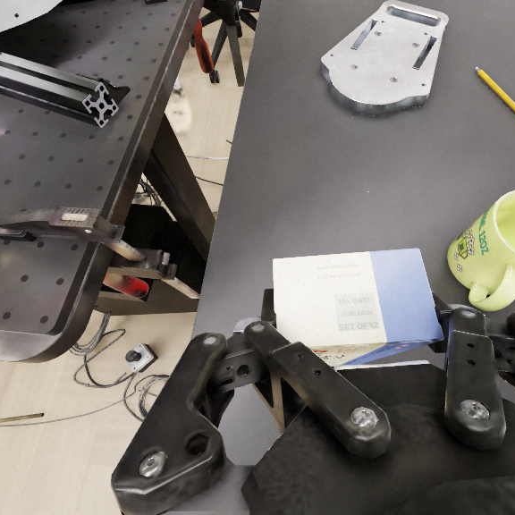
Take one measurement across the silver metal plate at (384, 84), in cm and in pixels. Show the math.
Physical size ≈ 17.3 cm
Opposite edges: (335, 45), (434, 71)
Apparent size = √((434 - 335)² + (71 - 45)²) = 102 px
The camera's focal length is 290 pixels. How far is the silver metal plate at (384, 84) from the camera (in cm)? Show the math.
Distance = focal length · physical size / apparent size = 290 · 17.3 / 102 = 49.2 cm
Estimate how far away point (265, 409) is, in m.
0.310
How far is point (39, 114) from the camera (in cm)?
30.5
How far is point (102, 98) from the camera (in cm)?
28.5
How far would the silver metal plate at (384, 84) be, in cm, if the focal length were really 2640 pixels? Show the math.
Distance = focal length · physical size / apparent size = 2640 · 17.3 / 102 = 447.8 cm
